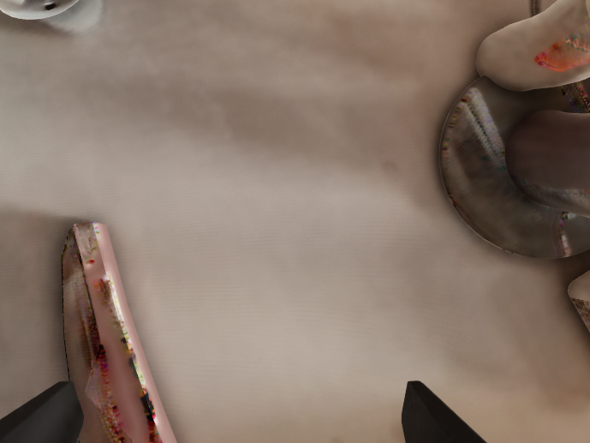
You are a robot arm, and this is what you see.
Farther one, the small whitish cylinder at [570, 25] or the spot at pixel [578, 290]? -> My answer is the spot at pixel [578, 290].
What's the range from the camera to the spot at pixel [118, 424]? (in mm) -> Around 140 mm.
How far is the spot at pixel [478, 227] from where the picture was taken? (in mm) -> 155 mm, roughly.
